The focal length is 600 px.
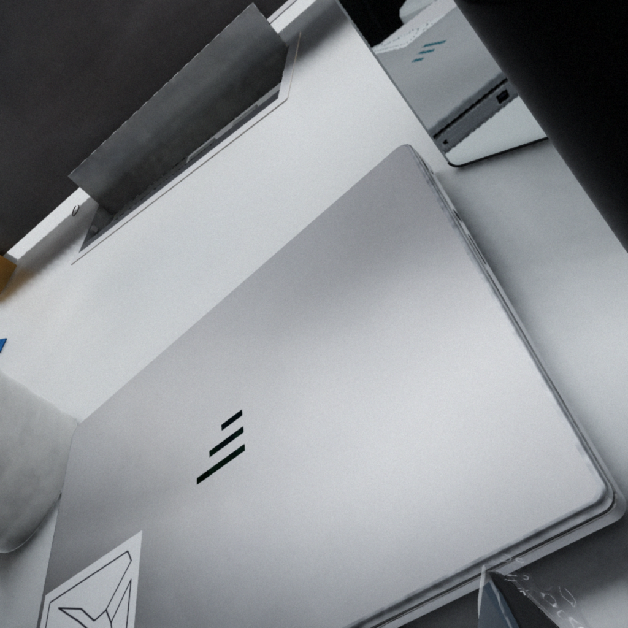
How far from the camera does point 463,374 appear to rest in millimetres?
227

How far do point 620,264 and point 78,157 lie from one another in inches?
30.11

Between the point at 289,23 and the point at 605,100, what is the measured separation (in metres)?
0.638

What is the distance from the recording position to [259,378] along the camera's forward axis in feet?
1.045

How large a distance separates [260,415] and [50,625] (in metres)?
0.178

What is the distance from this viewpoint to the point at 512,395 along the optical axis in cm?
20.8

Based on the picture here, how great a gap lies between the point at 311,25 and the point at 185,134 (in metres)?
0.204

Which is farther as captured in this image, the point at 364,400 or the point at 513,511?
the point at 364,400

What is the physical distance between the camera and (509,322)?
0.224 meters

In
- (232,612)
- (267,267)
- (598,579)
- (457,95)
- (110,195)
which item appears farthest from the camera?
(110,195)

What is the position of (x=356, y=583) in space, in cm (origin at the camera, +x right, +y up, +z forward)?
(1.5, -9.6, 21.4)

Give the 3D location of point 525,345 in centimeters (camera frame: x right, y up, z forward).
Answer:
(7.5, -1.1, 21.5)

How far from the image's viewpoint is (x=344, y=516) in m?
0.233

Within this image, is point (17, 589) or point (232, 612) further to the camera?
point (17, 589)

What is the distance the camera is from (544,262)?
0.259 meters

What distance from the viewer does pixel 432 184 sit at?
0.299 metres

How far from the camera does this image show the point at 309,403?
28.0 centimetres
